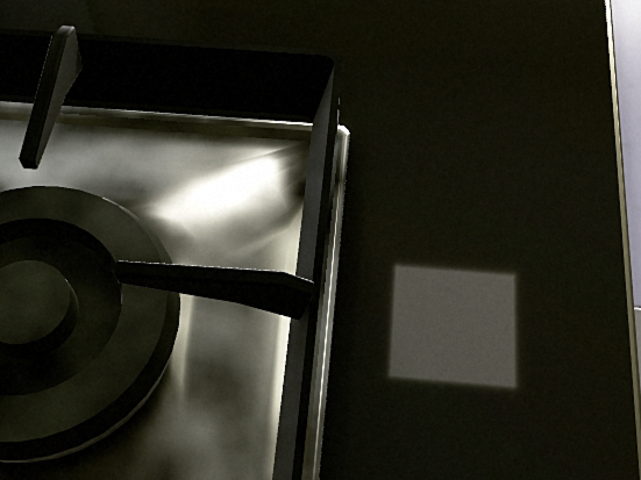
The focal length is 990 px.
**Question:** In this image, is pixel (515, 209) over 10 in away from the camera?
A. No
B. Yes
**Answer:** B. Yes

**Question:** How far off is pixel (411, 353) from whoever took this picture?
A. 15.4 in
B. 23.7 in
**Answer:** A. 15.4 in

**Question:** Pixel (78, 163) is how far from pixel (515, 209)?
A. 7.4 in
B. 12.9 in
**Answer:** A. 7.4 in

